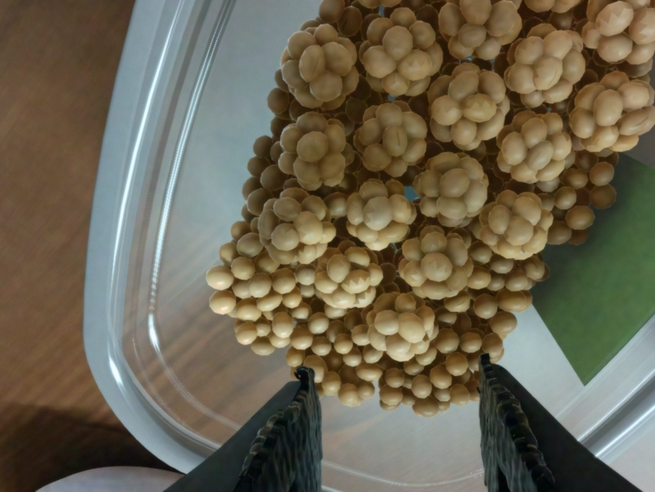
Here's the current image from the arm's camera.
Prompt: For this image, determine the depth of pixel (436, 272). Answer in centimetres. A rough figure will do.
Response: The depth is 10 centimetres.

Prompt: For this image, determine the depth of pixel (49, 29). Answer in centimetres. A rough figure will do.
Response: The depth is 15 centimetres.

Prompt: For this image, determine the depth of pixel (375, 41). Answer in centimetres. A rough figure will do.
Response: The depth is 10 centimetres.

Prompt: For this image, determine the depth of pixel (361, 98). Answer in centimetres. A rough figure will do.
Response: The depth is 11 centimetres.

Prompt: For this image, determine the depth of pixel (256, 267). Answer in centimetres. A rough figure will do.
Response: The depth is 13 centimetres.

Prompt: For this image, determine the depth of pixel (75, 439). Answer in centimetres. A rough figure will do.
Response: The depth is 23 centimetres.

